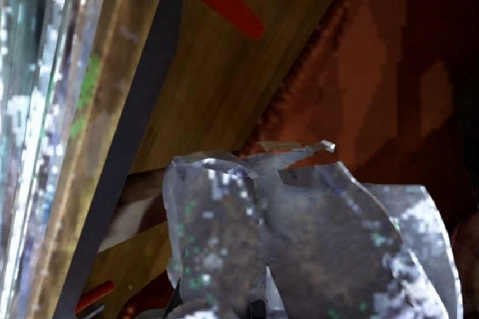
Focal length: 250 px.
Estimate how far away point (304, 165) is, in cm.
37.8
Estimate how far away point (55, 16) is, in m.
0.12
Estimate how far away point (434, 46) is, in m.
0.29
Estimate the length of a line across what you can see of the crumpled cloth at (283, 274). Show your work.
True size ~ 14.8 cm
Edges: (168, 275), (458, 274)
Size in pixels = sqrt((458 - 168)**2 + (275 - 274)**2) = 290 px
